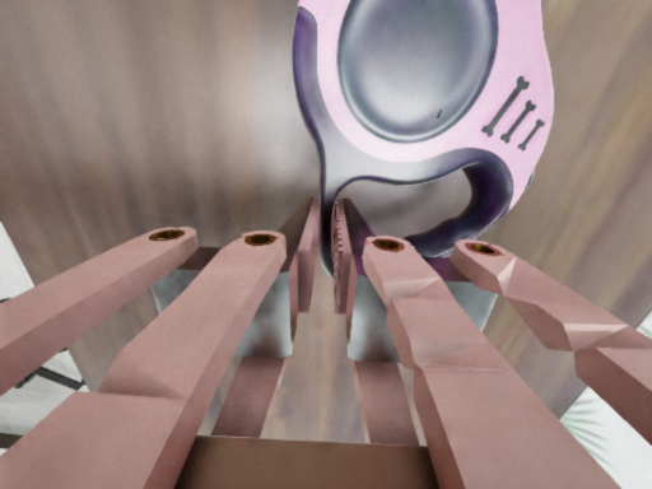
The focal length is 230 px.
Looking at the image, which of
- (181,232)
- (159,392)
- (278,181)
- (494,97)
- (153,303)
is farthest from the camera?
(153,303)

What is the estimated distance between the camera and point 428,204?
17.9 centimetres

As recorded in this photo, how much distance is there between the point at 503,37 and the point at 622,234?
232 millimetres

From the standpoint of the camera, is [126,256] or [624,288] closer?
[126,256]

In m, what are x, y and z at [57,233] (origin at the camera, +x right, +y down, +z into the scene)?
(-0.233, -0.009, 0.196)

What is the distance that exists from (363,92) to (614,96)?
0.653 ft

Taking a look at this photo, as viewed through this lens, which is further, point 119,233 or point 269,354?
point 119,233

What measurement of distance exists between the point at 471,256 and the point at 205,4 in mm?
198

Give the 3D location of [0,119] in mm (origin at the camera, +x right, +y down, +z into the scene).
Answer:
(-232, -89, 161)

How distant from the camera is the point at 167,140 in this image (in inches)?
6.47

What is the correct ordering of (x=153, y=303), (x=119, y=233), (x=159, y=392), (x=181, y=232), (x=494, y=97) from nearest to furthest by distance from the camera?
(x=159, y=392) → (x=181, y=232) → (x=494, y=97) → (x=119, y=233) → (x=153, y=303)

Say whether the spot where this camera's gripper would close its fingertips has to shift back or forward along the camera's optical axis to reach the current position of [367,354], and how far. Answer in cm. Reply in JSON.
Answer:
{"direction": "back", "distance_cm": 5.8}

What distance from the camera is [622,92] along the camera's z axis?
0.147m

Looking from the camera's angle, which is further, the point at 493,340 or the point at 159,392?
the point at 493,340

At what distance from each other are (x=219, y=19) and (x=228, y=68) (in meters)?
0.024

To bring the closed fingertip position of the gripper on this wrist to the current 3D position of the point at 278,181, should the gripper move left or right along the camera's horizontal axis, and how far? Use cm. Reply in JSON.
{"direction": "left", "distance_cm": 3.7}

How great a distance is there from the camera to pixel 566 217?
0.181 metres

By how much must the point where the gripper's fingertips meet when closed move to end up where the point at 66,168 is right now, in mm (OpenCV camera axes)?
(-200, -47, 66)

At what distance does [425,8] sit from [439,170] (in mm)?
46

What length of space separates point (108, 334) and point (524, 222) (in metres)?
0.415

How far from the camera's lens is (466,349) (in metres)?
0.022

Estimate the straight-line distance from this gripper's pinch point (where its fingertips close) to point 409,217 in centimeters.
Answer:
10.2

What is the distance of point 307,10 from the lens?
0.065 metres

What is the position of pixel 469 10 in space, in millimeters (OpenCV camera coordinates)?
(41, -67, 65)

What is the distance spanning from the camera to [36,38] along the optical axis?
14.2 cm

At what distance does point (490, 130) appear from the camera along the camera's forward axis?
0.255 feet

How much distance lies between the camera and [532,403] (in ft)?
0.057
